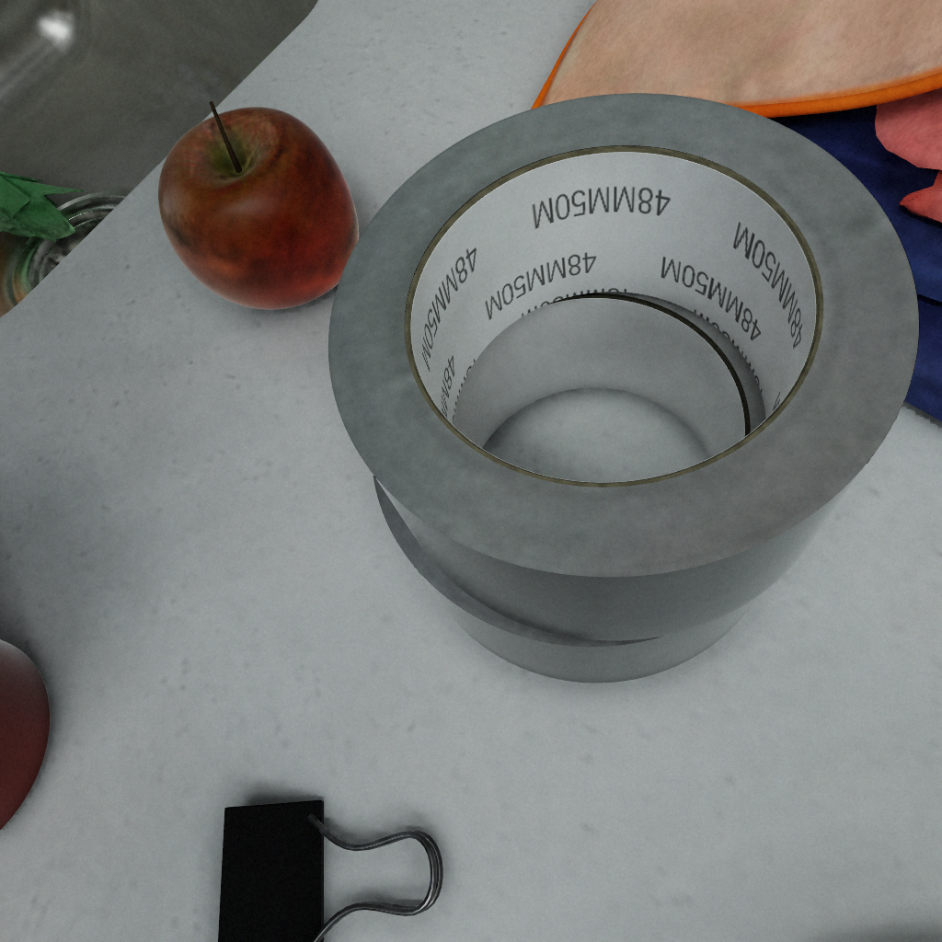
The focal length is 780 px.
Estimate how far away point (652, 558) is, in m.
0.13
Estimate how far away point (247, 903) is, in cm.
20.3
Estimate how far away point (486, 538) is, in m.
0.14
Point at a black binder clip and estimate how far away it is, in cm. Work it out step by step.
Location: (283, 888)
Opposite edges: (221, 871), (443, 871)
Span in the image = 443 - 221 = 222 px
Physical span: about 5.9 cm
Distance from the camera = focal length * physical span / span in the image = 780 * 5.9 / 222 = 20.7 cm
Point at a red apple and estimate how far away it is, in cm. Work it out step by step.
Location: (251, 214)
Opposite edges: (200, 282), (319, 137)
Span in the image = sqrt((319 - 200)^2 + (282 - 137)^2) = 188 px
Physical span: about 6.4 cm
Distance from the camera = focal length * physical span / span in the image = 780 * 6.4 / 188 = 26.6 cm
